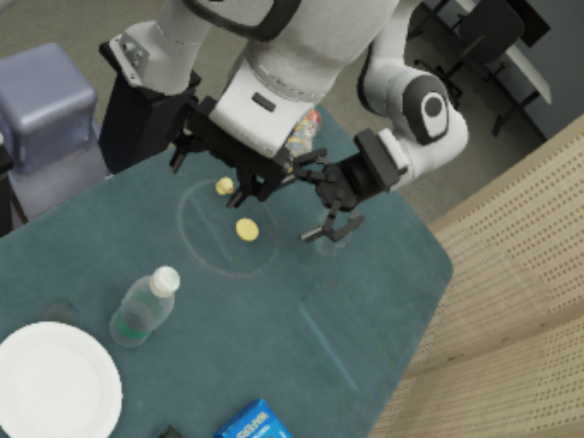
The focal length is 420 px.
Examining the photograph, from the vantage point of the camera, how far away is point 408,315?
0.964 metres

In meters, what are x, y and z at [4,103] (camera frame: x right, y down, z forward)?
(-0.548, -0.218, 0.640)

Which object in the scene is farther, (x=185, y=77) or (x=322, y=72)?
(x=185, y=77)

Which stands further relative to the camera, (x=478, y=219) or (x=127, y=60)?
(x=478, y=219)

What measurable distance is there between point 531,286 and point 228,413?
97.1 cm

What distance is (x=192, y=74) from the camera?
0.946m

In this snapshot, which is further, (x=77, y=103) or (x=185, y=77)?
(x=185, y=77)

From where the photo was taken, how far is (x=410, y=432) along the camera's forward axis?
1170mm

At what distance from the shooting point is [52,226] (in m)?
0.622

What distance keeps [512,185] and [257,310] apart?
0.777 meters

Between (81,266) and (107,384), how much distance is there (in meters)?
0.199

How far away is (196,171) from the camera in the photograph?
0.841m

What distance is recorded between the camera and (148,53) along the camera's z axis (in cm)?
79.5

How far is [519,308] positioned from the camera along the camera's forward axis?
1.170 meters

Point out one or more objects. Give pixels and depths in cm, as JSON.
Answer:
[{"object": "clear water bottle", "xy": [129, 322], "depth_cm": 50.8}, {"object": "white round plate", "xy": [55, 414], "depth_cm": 48.9}]

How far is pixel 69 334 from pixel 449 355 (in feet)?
4.292

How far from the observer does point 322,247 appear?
0.925m

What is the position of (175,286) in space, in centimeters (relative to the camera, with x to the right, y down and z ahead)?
(-13.1, 7.7, 45.2)
